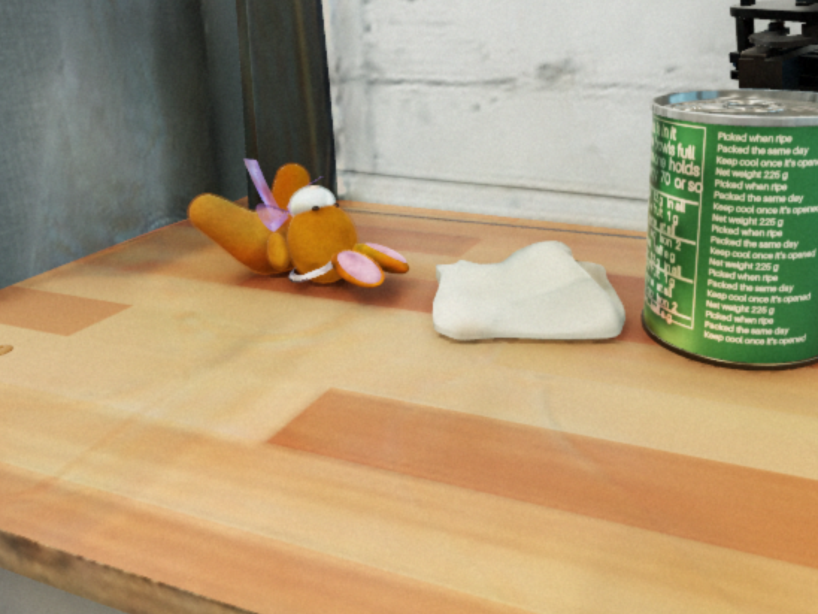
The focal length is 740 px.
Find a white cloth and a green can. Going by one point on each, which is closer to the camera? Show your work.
White cloth: pixel (527, 280), depth ≈ 28.6 cm
Green can: pixel (714, 236), depth ≈ 21.7 cm
Comparison: 21.7 < 28.6
Closer: green can
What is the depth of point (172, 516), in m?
0.166
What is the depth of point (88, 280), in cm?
31.1
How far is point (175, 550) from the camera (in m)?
0.155
